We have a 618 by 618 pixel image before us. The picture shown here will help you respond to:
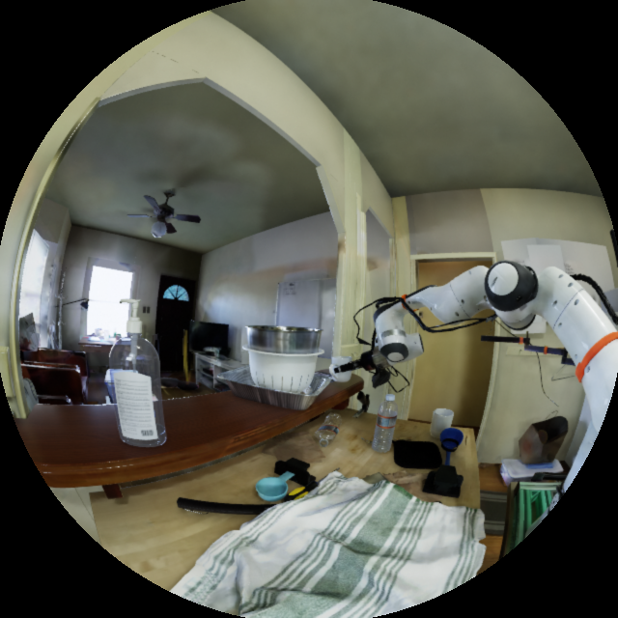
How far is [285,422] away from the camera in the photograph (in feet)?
1.645

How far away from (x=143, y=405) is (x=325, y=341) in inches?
89.62

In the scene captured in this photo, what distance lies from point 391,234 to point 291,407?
198.5 cm

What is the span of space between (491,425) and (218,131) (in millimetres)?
3488

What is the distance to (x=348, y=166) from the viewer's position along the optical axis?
4.006ft

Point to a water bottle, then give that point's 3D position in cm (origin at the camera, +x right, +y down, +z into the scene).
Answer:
(386, 409), at (23.2, 30.1, 57.3)

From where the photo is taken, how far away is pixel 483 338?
71.0cm

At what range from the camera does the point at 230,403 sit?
1.841 feet

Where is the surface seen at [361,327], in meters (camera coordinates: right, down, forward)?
(0.320, 0.115, 1.294)

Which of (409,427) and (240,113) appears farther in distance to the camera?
(240,113)

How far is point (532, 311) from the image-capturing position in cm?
27.4

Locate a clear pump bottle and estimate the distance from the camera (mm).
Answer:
(137, 426), 250 mm

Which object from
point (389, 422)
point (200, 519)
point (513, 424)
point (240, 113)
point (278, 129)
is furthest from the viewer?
point (513, 424)

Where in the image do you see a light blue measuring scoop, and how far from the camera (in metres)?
(272, 494), 0.364 metres

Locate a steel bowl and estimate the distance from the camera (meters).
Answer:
(261, 342), 0.591 meters

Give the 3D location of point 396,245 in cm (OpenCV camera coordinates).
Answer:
(90.9, -65.8, 207.2)

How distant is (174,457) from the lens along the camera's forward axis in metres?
0.267

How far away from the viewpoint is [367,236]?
7.501 ft

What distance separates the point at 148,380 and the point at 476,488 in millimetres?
769

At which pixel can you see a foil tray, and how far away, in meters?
(267, 396), 0.577 meters

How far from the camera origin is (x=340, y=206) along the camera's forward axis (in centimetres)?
111.2
